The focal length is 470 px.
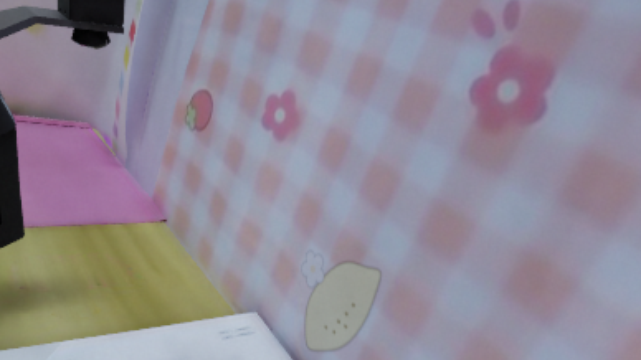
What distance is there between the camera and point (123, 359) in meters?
0.253

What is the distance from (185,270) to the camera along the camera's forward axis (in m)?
0.380

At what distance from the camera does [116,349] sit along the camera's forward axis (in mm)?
259

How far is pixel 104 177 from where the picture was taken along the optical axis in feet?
1.551

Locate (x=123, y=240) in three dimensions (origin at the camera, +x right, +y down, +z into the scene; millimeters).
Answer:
(-171, 52, 386)

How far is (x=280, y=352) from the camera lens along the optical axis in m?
0.303

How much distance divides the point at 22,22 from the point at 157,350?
18.7cm

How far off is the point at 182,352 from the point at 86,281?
0.102 m

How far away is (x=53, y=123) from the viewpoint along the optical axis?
21.39 inches

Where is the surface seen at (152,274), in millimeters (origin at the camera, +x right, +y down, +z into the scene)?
(-135, 75, 357)

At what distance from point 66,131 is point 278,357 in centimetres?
40.5

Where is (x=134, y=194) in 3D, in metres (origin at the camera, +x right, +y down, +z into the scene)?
(-0.192, 0.015, 0.464)

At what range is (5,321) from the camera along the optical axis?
0.863ft

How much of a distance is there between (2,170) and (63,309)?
0.115 metres

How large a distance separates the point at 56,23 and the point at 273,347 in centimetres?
22.5

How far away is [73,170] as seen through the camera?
1.509 feet

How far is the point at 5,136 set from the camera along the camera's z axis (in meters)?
0.205
